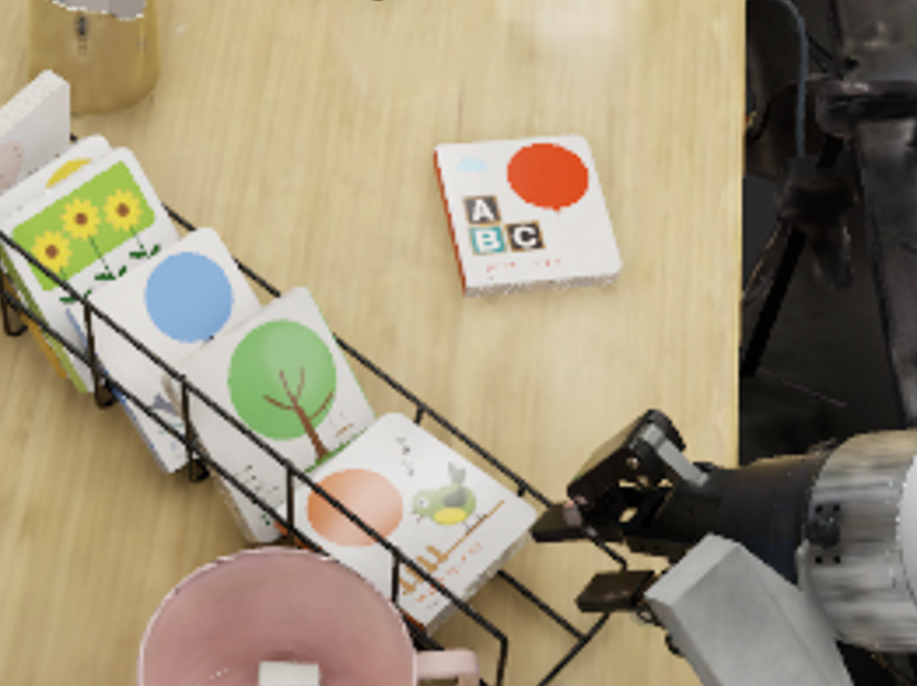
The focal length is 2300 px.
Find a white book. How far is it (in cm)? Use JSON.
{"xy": [1, 204], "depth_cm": 118.5}
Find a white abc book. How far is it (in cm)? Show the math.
Location: (537, 208)
Edge pixels: (448, 222), (604, 207)
Size in pixels = √((604 - 448)² + (222 - 207)²) = 157 px
Physical size ≈ 9.1 cm
Distance from the camera = focal length · physical size / size in pixels = 2300 · 9.1 / 157 = 133.3 cm
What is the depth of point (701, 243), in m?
1.307
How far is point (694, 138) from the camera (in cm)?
135.3
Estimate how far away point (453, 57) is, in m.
1.374
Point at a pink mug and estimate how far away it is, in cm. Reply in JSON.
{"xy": [365, 652], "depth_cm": 109.4}
